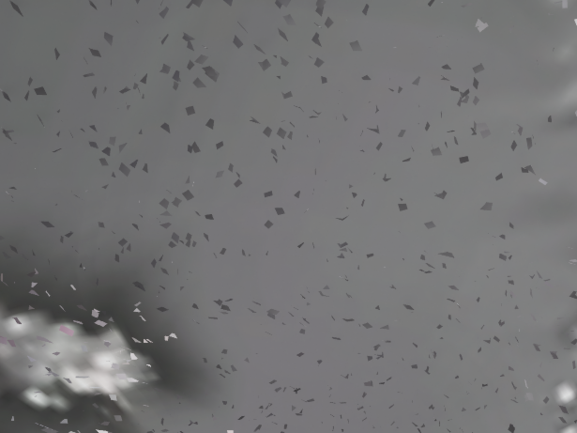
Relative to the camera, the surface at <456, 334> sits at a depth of 8 cm.
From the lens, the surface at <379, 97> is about 7 cm away.
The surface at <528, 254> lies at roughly 8 cm from the camera.
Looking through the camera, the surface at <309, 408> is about 9 cm away.
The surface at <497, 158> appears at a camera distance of 7 cm.
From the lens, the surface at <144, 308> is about 8 cm away.
